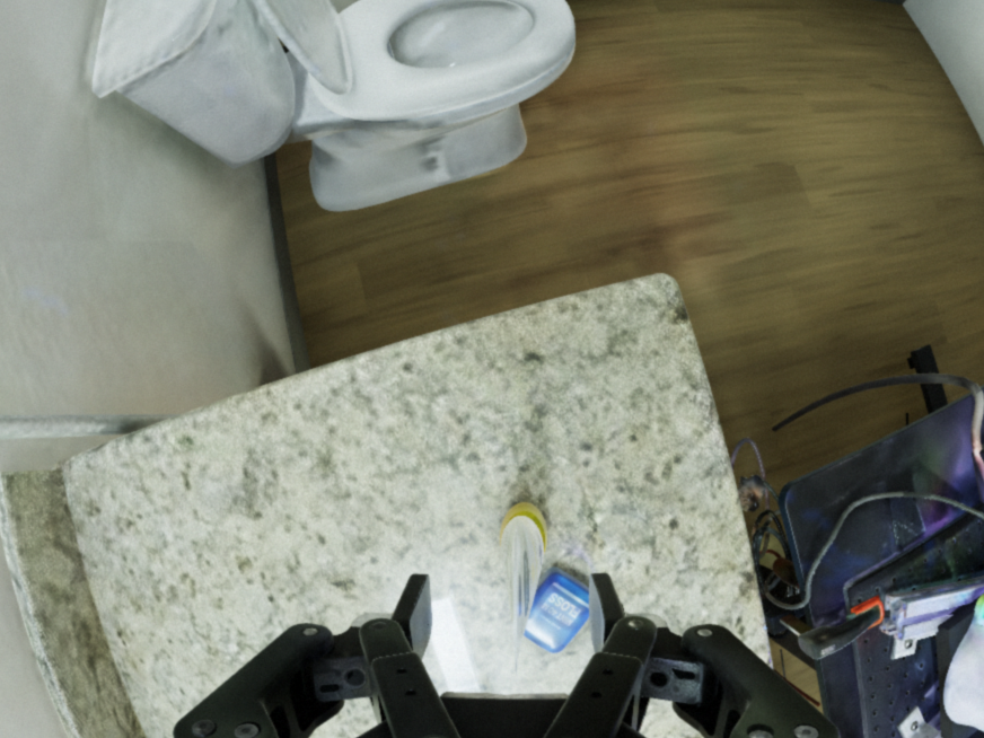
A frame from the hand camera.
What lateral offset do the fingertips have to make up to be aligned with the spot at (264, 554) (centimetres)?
From here, 18.8 centimetres left.
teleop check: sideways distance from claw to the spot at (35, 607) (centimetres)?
38.0 centimetres left, approximately.
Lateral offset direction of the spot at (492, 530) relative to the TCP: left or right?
Hmm, left.
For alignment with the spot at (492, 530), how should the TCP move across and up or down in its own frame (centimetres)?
Move 1.7 centimetres left and 4.0 centimetres down.
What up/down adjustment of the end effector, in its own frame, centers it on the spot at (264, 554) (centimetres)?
Move 6.3 centimetres down.
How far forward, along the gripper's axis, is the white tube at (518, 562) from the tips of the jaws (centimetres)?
Estimated 3.2 centimetres.
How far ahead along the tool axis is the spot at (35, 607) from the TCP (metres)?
Approx. 0.085 metres.
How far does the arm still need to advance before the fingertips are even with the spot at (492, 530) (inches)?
7.0 inches more.
